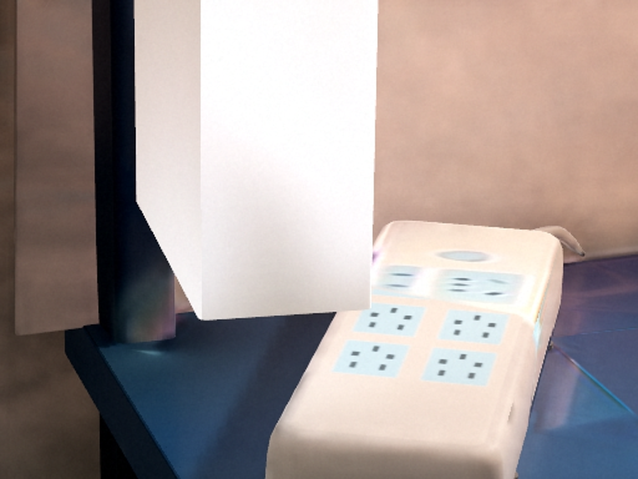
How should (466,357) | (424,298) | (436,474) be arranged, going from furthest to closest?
(424,298) > (466,357) > (436,474)

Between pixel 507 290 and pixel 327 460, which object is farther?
pixel 507 290

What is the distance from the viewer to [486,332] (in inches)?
30.74

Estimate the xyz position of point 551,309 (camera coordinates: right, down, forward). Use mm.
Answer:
(87, 26, 840)

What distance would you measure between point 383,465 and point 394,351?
0.078 meters

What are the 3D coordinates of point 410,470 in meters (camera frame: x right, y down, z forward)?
(0.028, 0.071, 0.690)

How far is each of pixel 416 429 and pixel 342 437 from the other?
0.024 meters

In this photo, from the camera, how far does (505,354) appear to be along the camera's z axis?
0.761m

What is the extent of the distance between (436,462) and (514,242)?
0.201 m

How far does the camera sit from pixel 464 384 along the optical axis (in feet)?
2.413

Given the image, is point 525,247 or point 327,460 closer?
point 327,460

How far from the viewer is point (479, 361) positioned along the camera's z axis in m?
0.755

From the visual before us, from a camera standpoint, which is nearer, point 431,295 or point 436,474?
point 436,474

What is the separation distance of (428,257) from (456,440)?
171 mm

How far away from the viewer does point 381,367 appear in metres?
0.748

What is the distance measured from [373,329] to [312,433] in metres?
0.091

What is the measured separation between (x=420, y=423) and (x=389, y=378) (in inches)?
1.48

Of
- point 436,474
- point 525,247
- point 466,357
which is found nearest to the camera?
point 436,474

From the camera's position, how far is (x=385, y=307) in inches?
31.58

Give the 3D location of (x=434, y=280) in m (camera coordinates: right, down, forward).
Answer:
(0.043, 0.015, 0.831)

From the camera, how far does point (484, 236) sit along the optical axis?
87.9cm

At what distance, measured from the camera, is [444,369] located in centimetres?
74.7

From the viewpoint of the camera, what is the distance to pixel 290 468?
697 millimetres
